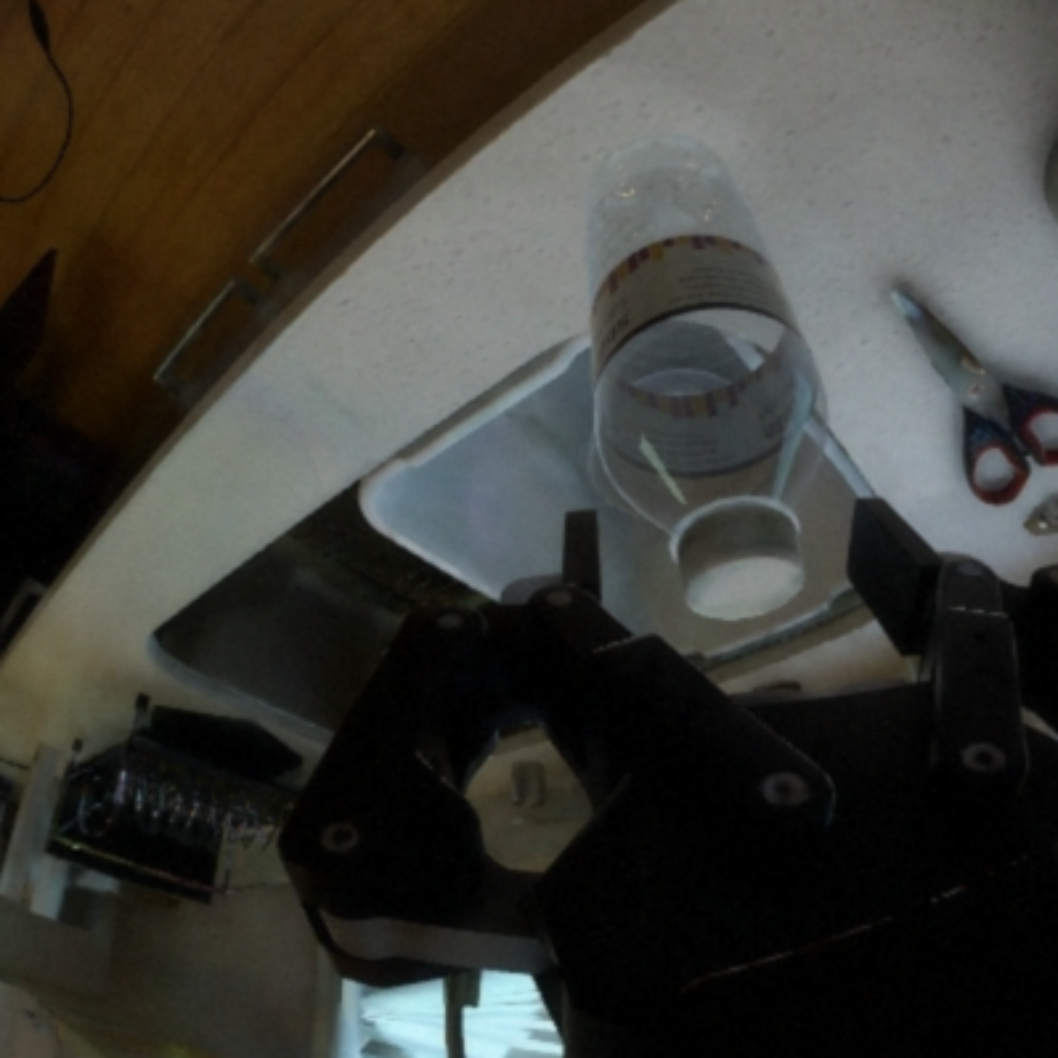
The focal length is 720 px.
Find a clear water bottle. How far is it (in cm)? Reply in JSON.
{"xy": [701, 436], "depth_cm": 16.4}
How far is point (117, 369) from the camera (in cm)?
152.7
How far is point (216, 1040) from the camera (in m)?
0.998
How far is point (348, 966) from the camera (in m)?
0.074
